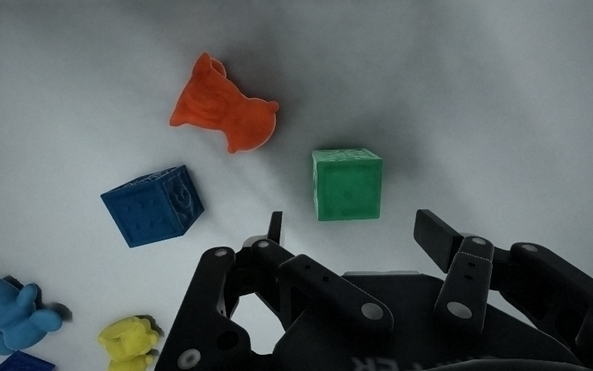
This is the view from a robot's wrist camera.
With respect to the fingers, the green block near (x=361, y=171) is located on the right.
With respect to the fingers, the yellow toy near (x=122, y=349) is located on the left.
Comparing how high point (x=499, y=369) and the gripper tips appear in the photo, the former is lower.
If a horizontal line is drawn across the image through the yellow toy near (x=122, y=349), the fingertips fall above it.
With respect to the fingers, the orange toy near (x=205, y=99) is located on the left.
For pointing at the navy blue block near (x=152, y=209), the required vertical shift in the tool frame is down.
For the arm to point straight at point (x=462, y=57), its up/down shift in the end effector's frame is 113 millimetres up.
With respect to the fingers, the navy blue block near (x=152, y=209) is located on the left.
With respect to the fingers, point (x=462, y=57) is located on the right.
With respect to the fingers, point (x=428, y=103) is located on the right.
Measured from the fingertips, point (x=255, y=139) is 102 millimetres away.
